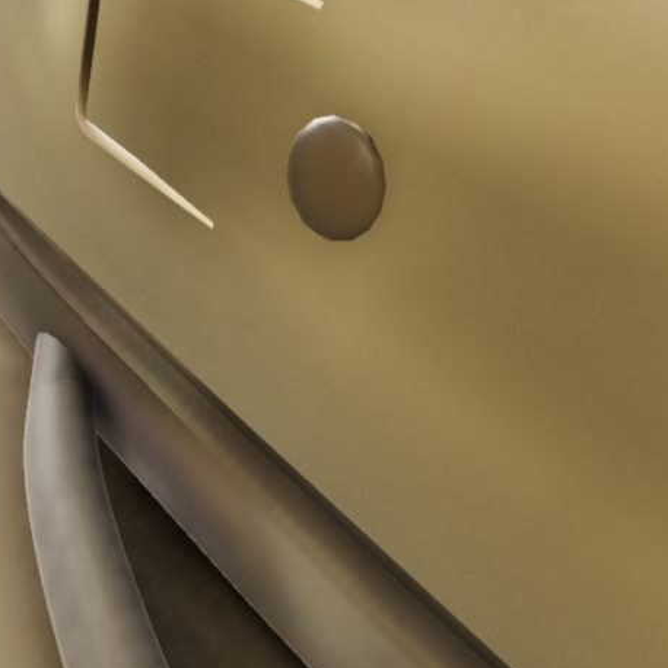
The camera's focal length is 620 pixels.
the spot at 158,550 depth from viewpoint	3.4 inches
depth reading for the spot at 80,298	3.5 inches
range to the spot at 471,547	1.6 inches
line length the spot at 158,550 to the spot at 60,312	1.4 inches
depth reading for the spot at 279,540	2.8 inches
distance from camera to the spot at 24,136	2.4 inches
